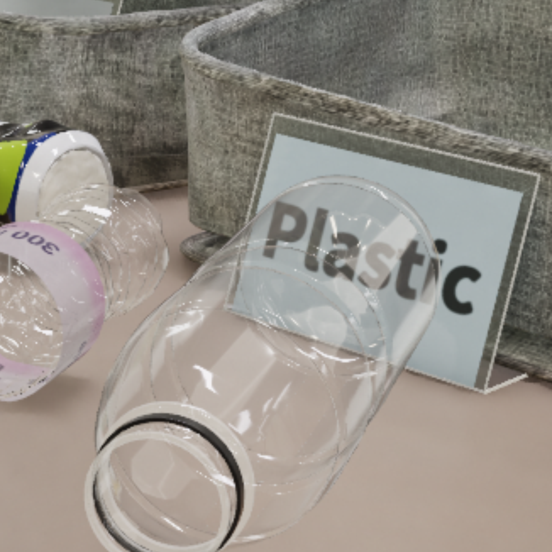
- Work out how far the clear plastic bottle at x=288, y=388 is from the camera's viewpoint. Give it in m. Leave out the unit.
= 0.543
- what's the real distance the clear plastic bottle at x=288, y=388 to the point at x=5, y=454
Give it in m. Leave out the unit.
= 0.130
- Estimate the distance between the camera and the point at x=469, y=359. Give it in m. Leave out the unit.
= 0.712
